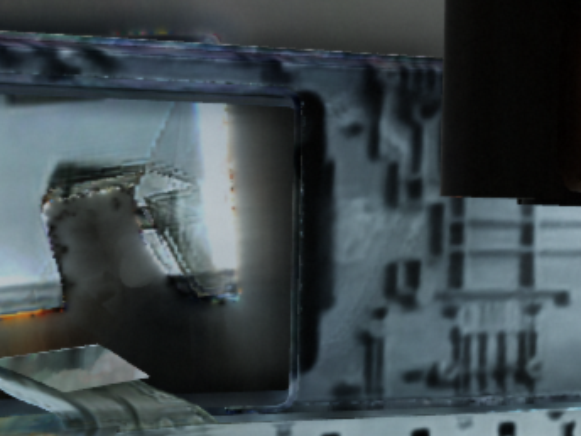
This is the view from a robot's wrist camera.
**Question:** Pixel x=294, y=4 is how far from the camera? Use a full sentence.
**Answer:** The camera sees pixel x=294, y=4 at a depth of 132 millimeters.

**Question:** Is pixel x=220, y=36 at a shallower depth than pixel x=61, y=386? Reply YES or NO.
**Answer:** NO

**Question:** pixel x=211, y=370 further than 300 millimeters from cam
Reply YES or NO.
**Answer:** NO

**Question:** Say the depth of pixel x=345, y=289. Use a full sentence.
**Answer:** Pixel x=345, y=289 sits 117 millimeters from the camera.

